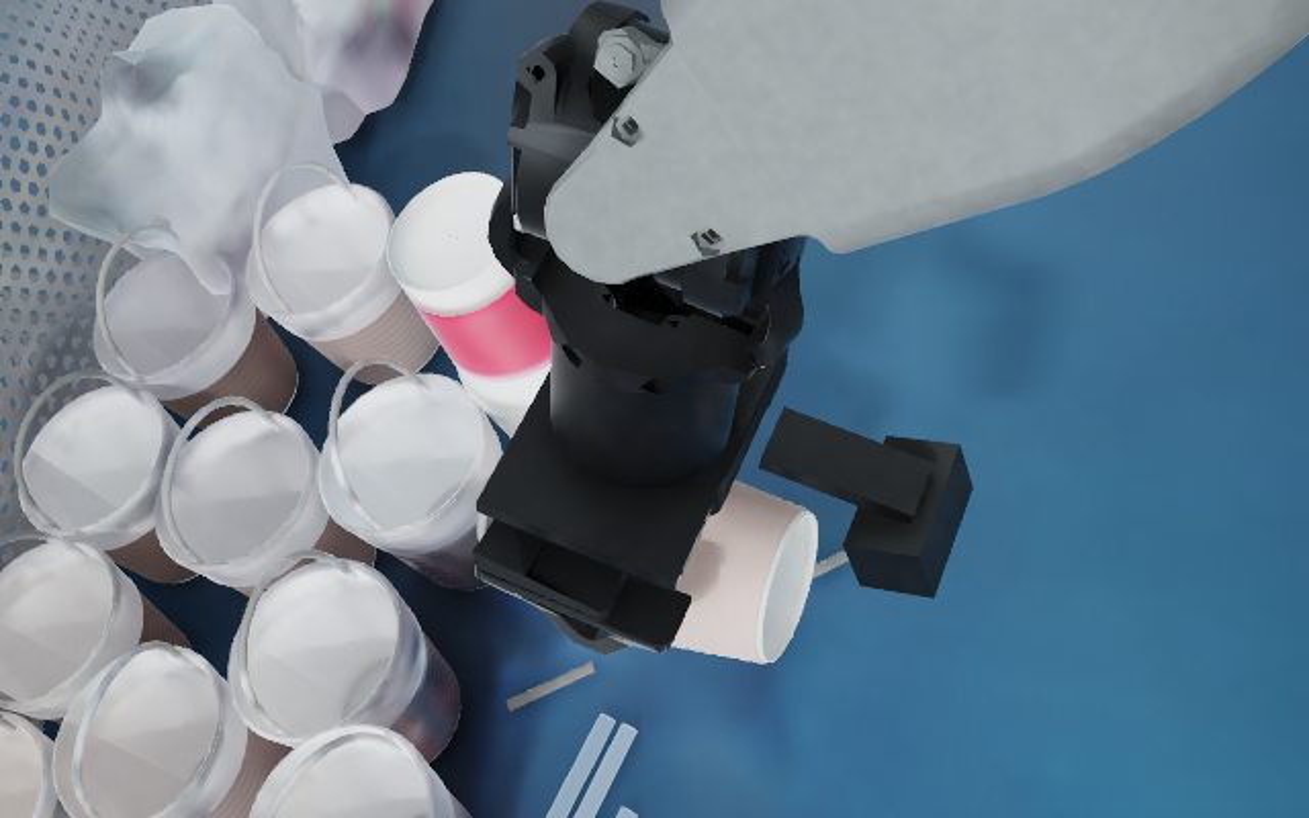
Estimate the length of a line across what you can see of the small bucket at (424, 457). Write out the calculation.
Physical size ≈ 7.6 cm
Opposite edges: (399, 560), (419, 374)
Size in pixels = sqrt((419 - 399)^2 + (560 - 374)^2) = 187 px
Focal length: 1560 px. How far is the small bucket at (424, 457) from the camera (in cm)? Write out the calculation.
Depth = focal length * physical size / size in pixels = 1560 * 7.6 / 187 = 63.4 cm
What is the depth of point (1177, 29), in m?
0.29
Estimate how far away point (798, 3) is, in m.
0.31
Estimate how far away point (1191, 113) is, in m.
0.30
